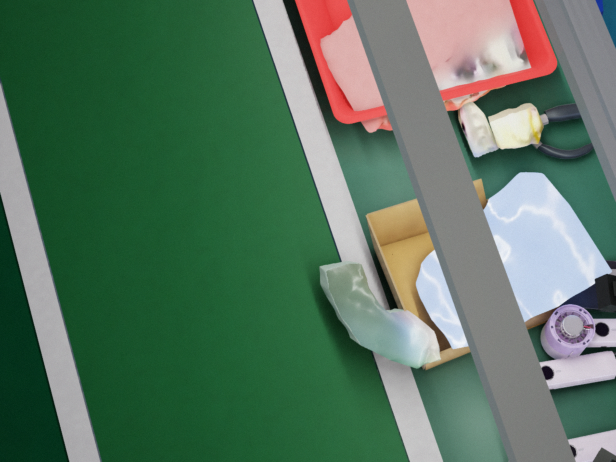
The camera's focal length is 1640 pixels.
Query: Find the distance between pixel column 560, row 143 and the camera.
Options: 1.49 m | 3.88 m | 0.92 m | 2.40 m
Result: 2.40 m
Query: How far is it from the translucent pale green wrap located at column 411, row 340 over to the pliers located at column 556, row 111?
Options: 0.09 m | 0.43 m | 0.20 m | 0.90 m
Result: 0.43 m
Query: Depth reading at the pliers located at column 556, row 111?
Options: 2.39 m | 11.29 m | 5.19 m
Result: 2.39 m
Query: Where along the depth axis is pixel column 543, row 65, counting from the camera?
Options: 3.34 m | 1.70 m | 2.39 m | 1.22 m
Result: 2.39 m
Query: Along the viewing direction, how far away is the translucent pale green wrap located at column 411, row 340?
Options: 2.22 m | 1.52 m | 3.24 m | 1.04 m
Result: 2.22 m
Query: Tell me how far into the scene pixel column 34, row 312 sits, measured from the camera.
Options: 2.35 m | 3.74 m
Result: 2.35 m
Query: In this picture, how far from the camera is pixel column 269, row 444?
Options: 2.26 m | 3.74 m
Result: 2.26 m
